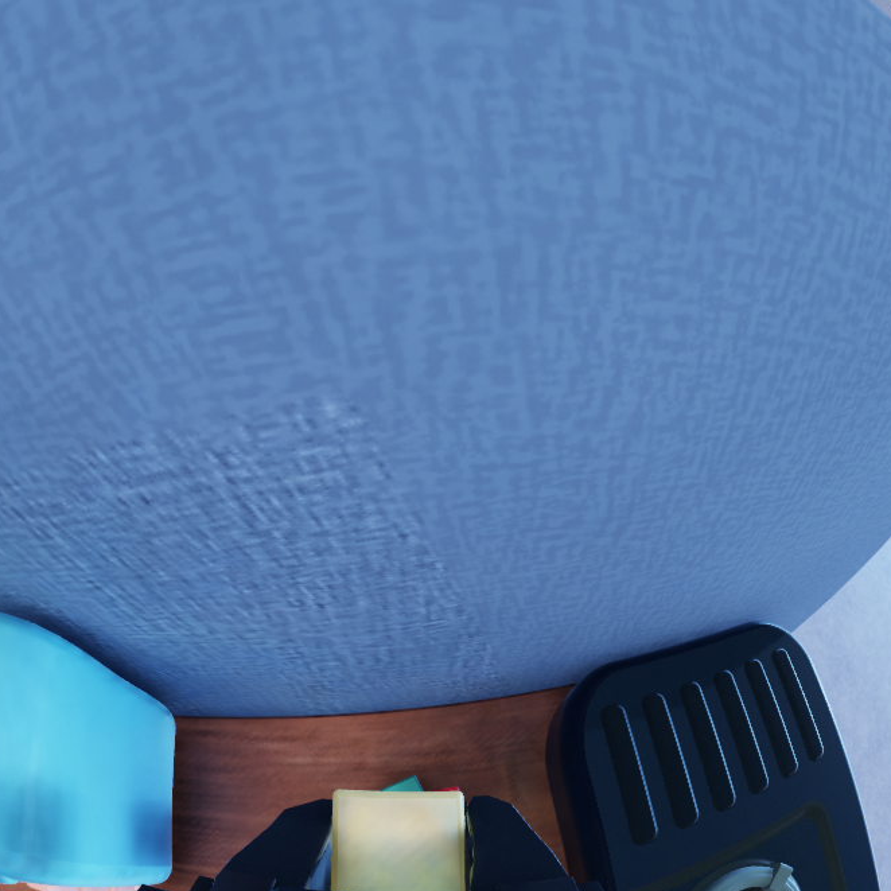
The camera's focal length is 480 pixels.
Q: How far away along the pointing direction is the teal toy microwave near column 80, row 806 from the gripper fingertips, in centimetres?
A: 1.9 centimetres.
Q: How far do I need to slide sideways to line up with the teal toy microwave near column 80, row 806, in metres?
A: Left by 0.116 metres.
